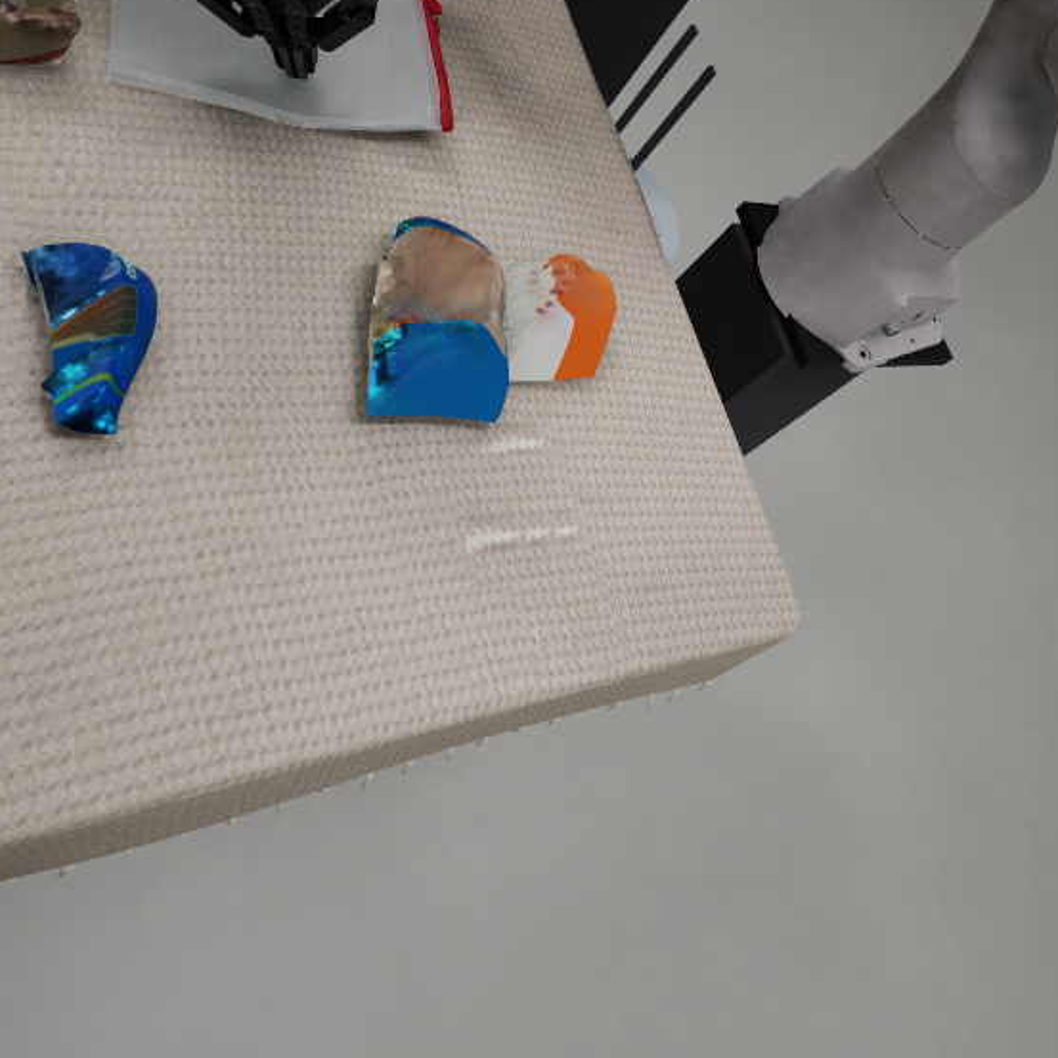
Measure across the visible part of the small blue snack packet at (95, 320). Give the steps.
Actual size ≈ 11.3 cm
Opposite edges: (85, 243), (112, 434)
Size in the image = sqrt((112 - 85)^2 + (434 - 243)^2) = 193 px
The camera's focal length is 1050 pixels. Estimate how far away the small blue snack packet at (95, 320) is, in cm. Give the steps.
Depth = focal length * actual size / size in the image = 1050 * 11.3 / 193 = 61.5 cm
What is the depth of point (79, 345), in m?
0.571
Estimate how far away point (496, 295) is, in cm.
71.8
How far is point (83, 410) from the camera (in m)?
0.566
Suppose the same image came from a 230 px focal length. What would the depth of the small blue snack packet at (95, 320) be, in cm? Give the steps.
Depth = focal length * actual size / size in the image = 230 * 11.3 / 193 = 13.5 cm
